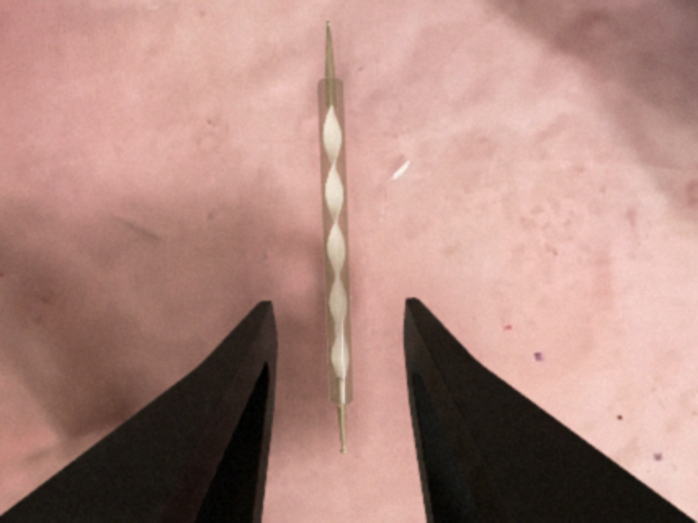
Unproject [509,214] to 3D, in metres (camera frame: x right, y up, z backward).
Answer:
(0.049, 0.014, -0.145)

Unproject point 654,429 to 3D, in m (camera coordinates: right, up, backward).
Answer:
(0.095, -0.052, -0.150)

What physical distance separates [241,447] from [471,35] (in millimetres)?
128

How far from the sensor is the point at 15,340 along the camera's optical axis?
14.9cm

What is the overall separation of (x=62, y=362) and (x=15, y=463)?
39 mm

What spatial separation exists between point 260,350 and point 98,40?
0.367ft

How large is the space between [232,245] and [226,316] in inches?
0.88

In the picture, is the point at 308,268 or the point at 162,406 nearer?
the point at 162,406

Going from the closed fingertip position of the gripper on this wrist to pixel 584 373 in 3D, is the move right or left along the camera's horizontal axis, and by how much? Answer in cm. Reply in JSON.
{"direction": "right", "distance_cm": 7.6}

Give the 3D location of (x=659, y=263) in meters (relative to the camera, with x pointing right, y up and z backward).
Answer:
(0.094, -0.001, -0.146)

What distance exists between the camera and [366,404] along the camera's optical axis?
15.0cm

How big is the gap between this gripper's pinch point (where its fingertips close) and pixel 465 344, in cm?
5.0

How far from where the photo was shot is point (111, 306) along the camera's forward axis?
0.487ft

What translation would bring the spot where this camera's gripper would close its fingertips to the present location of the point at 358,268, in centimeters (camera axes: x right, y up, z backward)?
(0.5, 1.2, -2.8)

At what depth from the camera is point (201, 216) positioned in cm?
14.6

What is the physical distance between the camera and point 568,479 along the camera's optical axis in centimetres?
5.4

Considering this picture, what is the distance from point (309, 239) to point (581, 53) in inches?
3.83

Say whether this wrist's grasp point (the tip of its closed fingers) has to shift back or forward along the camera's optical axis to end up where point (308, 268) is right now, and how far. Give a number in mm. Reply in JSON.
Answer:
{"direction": "forward", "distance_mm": 29}

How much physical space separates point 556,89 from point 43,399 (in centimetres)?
18.8

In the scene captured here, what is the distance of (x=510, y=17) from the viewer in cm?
14.0

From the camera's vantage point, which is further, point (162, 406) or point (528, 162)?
point (528, 162)

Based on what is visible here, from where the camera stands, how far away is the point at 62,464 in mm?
153

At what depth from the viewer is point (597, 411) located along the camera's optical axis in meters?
0.150

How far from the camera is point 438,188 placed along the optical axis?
14.5 cm
